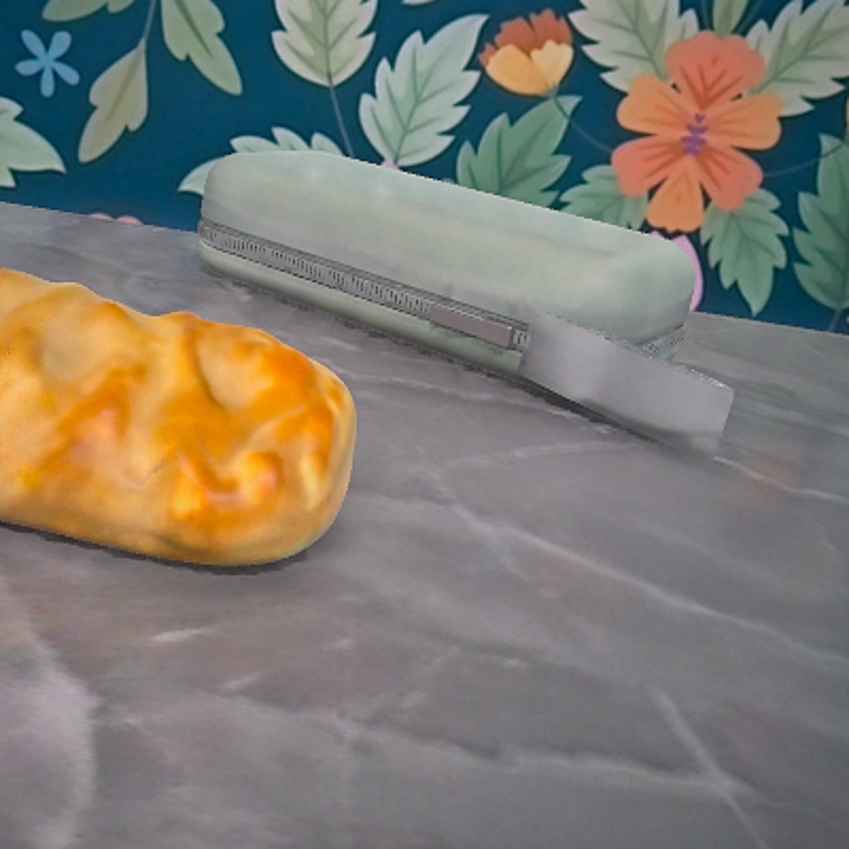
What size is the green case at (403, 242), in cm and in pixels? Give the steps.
Real size ≈ 16.8 cm
Edge pixels: (212, 169), (676, 346)
Apparent size = sqrt((676 - 212)^2 + (346 - 169)^2) = 497 px
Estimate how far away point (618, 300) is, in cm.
28.7
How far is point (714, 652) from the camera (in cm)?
18.8
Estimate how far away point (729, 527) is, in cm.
24.0
